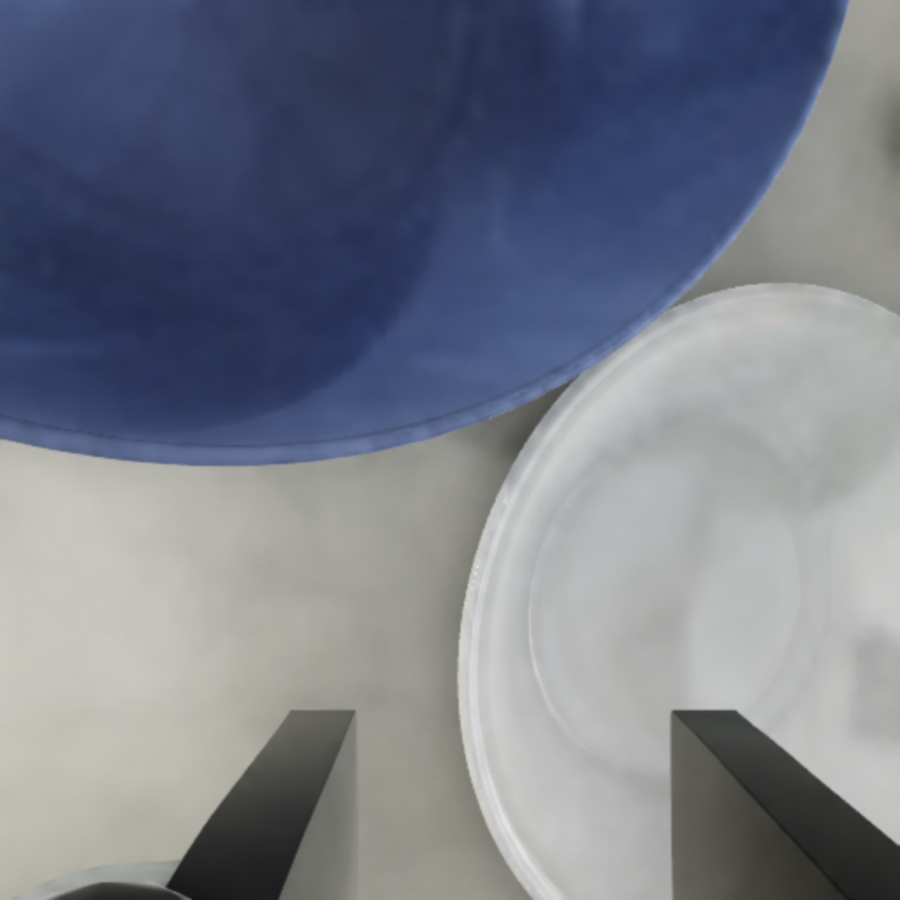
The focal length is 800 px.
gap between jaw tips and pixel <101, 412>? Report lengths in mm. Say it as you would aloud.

sixty-four millimetres

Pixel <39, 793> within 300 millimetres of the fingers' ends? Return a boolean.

true

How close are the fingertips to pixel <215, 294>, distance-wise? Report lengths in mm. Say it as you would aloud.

ninety-eight millimetres

